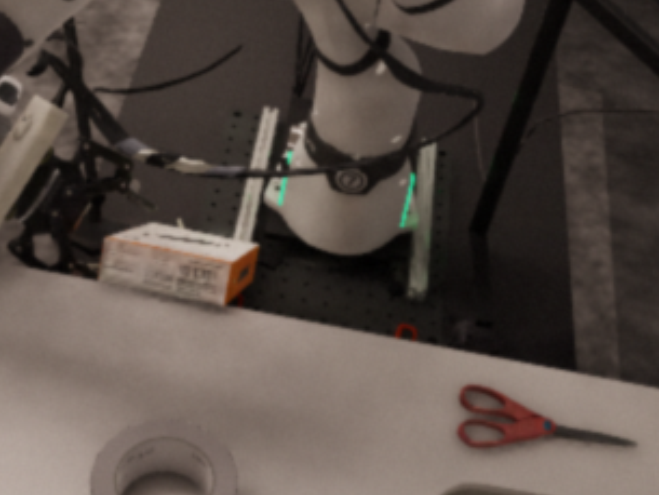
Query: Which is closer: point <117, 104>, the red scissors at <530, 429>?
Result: the red scissors at <530, 429>
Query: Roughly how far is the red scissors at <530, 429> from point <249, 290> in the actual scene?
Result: roughly 0.38 meters
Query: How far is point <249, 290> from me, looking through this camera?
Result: roughly 1.23 meters
